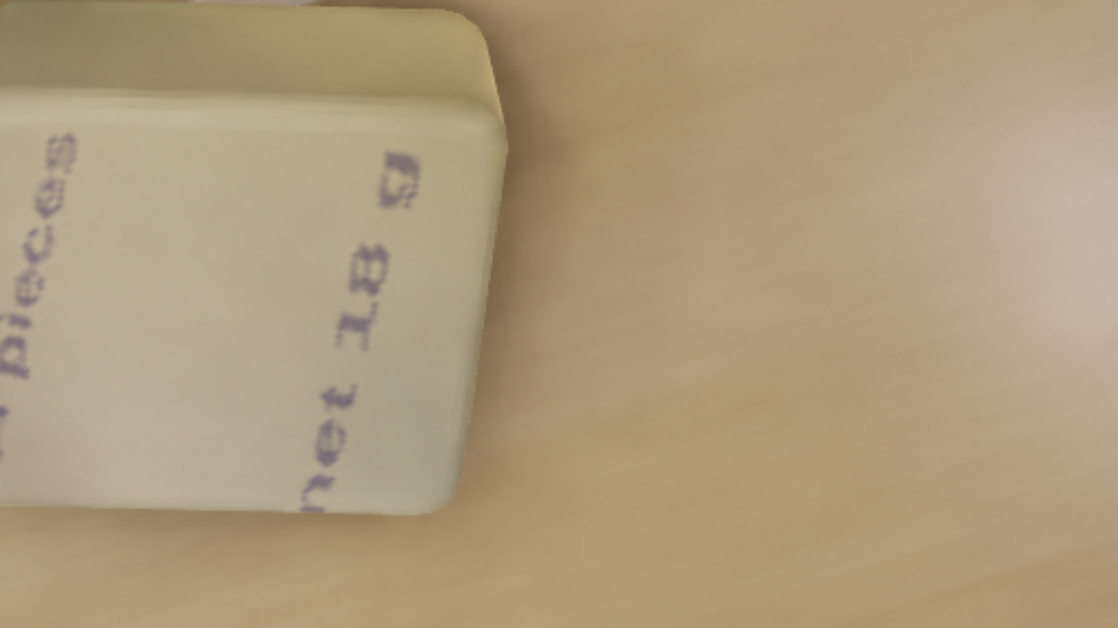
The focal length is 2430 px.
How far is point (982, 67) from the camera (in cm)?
21.2
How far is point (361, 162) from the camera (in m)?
0.191
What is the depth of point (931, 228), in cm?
22.0
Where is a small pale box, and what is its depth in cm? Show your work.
Pixel: (188, 178)
Edge pixels: (224, 510), (237, 4)
Size in the image = √((237 − 224)² + (510 − 4)²) = 506 px
Physical size ≈ 4.3 cm
Depth = focal length × physical size ÷ size in the image = 2430 × 4.3 ÷ 506 = 20.7 cm
